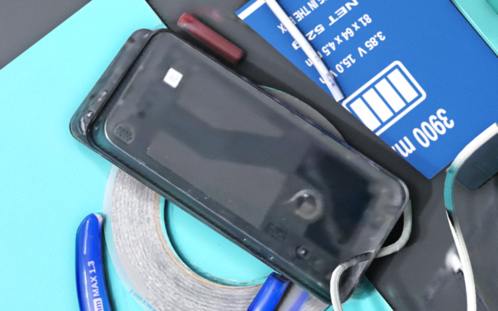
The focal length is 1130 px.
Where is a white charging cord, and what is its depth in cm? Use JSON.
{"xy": [465, 265], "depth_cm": 52.4}
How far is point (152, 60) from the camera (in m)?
0.58
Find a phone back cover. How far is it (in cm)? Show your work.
Location: (249, 197)
Edge pixels: (118, 78), (378, 251)
Size in pixels = √((378 - 118)² + (251 - 78)²) = 312 px
True size ≈ 15.8 cm
Distance = focal length · true size / size in pixels = 1130 · 15.8 / 312 = 57.2 cm
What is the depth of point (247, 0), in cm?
61.0
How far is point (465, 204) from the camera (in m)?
0.60
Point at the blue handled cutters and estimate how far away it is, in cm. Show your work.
Location: (88, 273)
Edge pixels: (74, 264), (102, 261)
Size in pixels = √((102 - 74)² + (264 - 261)²) = 28 px
True size ≈ 1.4 cm
Distance = focal length · true size / size in pixels = 1130 · 1.4 / 28 = 56.5 cm
